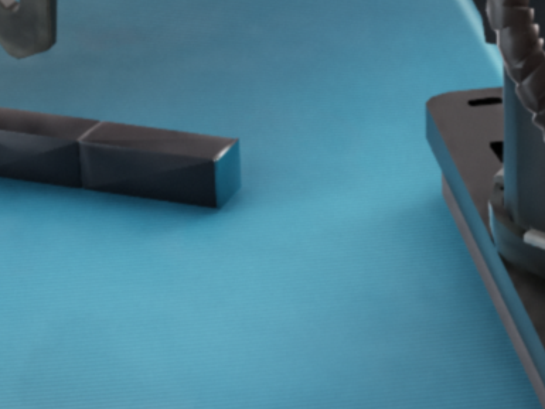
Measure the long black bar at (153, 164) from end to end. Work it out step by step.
Physical size: about 4.5 cm
Edge pixels: (90, 156), (240, 175)
Size in pixels = sqrt((240 - 90)^2 + (175 - 156)^2) = 151 px
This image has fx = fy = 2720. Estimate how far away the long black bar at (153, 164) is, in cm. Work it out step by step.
Depth = focal length * physical size / size in pixels = 2720 * 4.5 / 151 = 81.1 cm
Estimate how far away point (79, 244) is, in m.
0.78
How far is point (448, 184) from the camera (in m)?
0.78
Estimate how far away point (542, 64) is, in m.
0.58
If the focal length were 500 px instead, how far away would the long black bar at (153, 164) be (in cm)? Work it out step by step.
Depth = focal length * physical size / size in pixels = 500 * 4.5 / 151 = 14.9 cm
